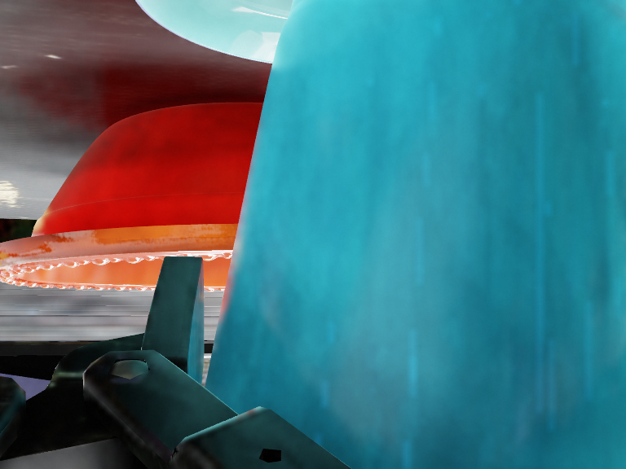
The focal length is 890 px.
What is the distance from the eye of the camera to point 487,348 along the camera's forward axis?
0.123 meters

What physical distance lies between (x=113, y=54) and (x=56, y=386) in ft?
0.450

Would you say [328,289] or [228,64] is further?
[228,64]

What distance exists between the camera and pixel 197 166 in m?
0.259

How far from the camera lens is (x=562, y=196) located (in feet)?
0.427

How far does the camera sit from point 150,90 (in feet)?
0.887

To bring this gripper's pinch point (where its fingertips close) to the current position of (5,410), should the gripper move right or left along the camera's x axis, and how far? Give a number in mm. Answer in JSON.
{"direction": "left", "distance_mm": 56}

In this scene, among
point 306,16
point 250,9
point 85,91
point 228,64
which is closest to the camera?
point 306,16

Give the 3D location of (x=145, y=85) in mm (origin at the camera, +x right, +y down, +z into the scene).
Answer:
(-50, -45, 265)

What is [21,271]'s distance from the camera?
26.6cm

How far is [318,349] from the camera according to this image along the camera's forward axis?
128mm

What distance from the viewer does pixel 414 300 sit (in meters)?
0.125

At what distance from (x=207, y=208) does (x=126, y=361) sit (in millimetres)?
136

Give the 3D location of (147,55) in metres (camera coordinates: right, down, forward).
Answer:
(-0.045, -0.048, 0.239)

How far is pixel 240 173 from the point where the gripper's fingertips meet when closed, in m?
0.097

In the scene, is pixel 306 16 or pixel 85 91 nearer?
pixel 306 16

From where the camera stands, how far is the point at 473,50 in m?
0.133

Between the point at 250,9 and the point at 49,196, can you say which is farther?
the point at 49,196

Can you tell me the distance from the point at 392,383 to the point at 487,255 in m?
0.022

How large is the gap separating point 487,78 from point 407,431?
5.2cm

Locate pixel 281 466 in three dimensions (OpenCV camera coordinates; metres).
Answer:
(-0.003, 0.023, 0.089)

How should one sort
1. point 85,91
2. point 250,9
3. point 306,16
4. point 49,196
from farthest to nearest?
point 49,196, point 85,91, point 250,9, point 306,16

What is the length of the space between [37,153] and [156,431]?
27.0 cm

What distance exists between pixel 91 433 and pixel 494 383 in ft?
0.176

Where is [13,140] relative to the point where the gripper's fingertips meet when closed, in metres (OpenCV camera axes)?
(-0.130, -0.044, 0.154)

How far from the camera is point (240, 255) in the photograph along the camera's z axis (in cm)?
14.9

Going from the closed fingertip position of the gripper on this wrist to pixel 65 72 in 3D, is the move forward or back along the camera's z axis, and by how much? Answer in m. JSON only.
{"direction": "forward", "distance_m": 0.078}
